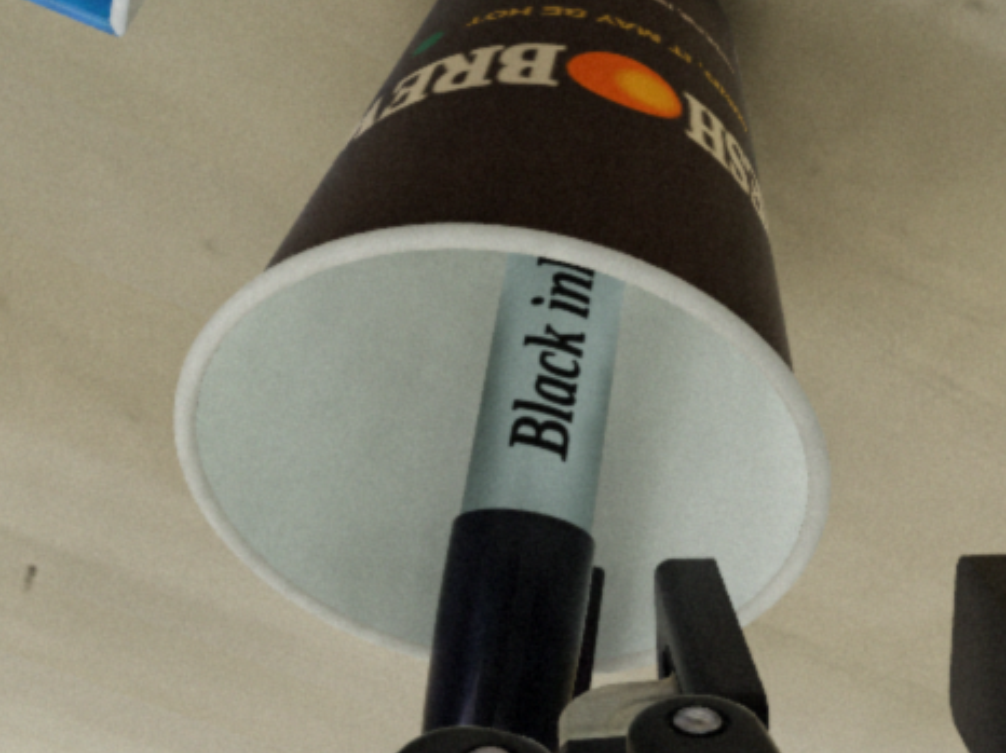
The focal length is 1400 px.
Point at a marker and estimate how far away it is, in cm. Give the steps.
Location: (566, 357)
Edges: (483, 381), (608, 402)
Apparent span = sqrt((608 - 483)**2 + (402 - 381)**2) = 127 px
Real span ~ 2.0 cm
Depth = focal length * real span / apparent span = 1400 * 2.0 / 127 = 22.0 cm
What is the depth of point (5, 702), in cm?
45.2
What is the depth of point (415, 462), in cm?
23.8
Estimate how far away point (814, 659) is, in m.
0.39
